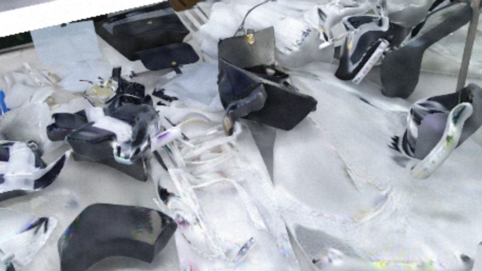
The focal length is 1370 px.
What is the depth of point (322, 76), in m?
4.20
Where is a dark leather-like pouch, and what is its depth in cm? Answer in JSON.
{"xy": [272, 105], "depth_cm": 398.0}
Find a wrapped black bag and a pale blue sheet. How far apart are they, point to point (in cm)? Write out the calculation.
Wrapped black bag: pixel (129, 134), depth ≈ 383.3 cm
Pale blue sheet: pixel (51, 41), depth ≈ 441.9 cm
Gap across the image ≈ 41.4 cm
Depth gap = 441.9 - 383.3 = 58.6 cm
Straight-line distance = √(gap across the image² + depth gap²) = √(41.4² + 58.6²) = 71.7 cm
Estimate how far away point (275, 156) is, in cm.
396.2
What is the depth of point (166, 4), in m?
4.52
